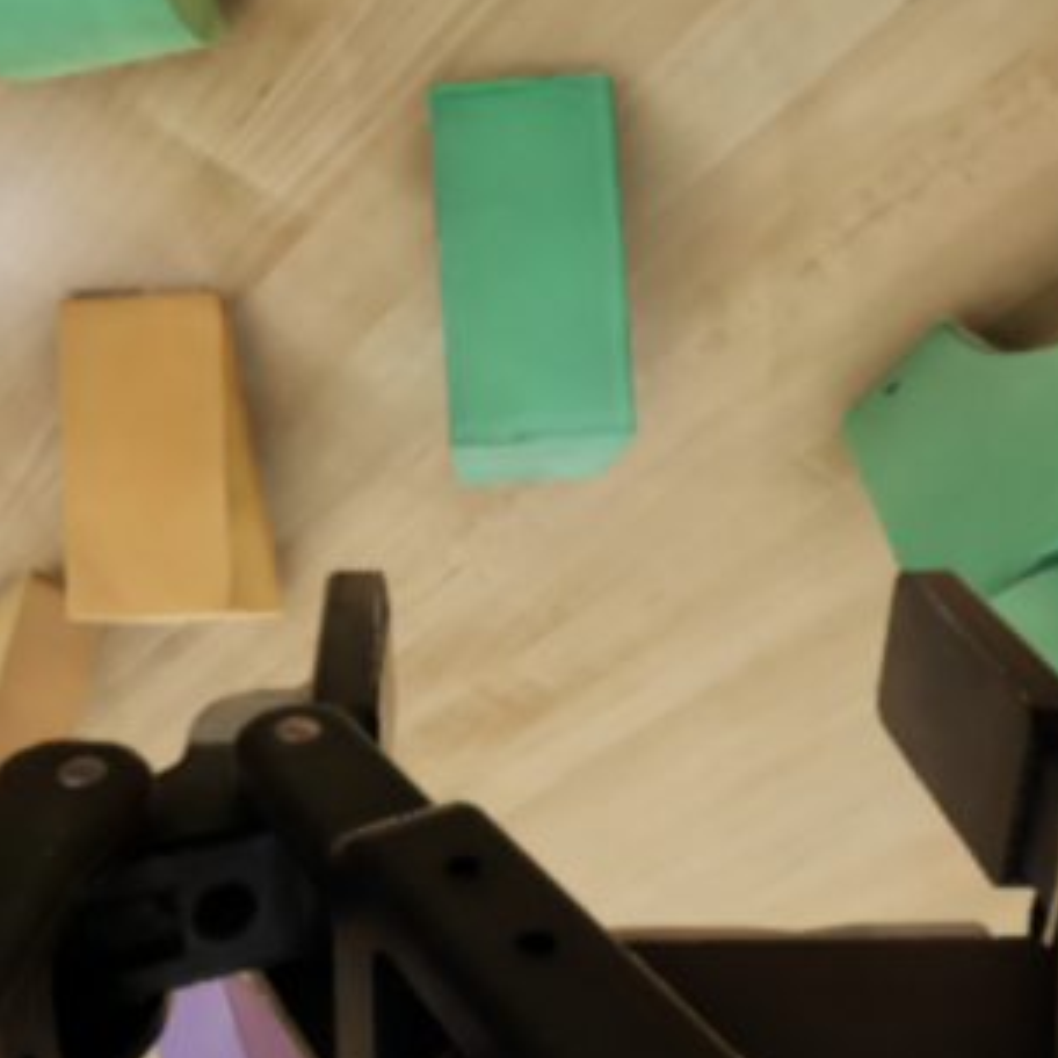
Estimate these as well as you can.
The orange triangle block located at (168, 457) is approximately four centimetres in width.
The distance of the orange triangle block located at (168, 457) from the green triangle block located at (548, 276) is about nine centimetres.
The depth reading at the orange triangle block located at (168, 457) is twenty-eight centimetres.
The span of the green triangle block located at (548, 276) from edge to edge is four centimetres.
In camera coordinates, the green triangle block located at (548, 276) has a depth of twenty-five centimetres.
